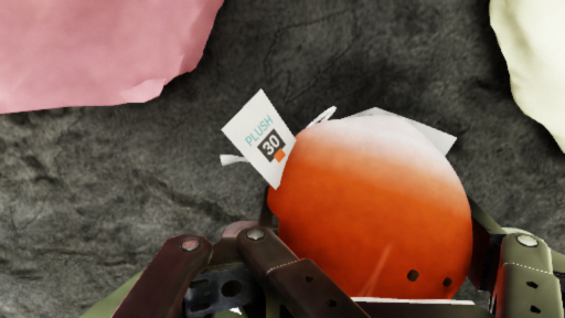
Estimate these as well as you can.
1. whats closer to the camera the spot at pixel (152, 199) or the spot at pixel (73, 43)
the spot at pixel (73, 43)
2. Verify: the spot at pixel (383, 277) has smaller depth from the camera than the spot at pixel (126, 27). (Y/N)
Y
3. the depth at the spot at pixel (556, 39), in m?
0.155m
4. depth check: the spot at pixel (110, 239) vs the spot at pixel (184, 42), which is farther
the spot at pixel (110, 239)
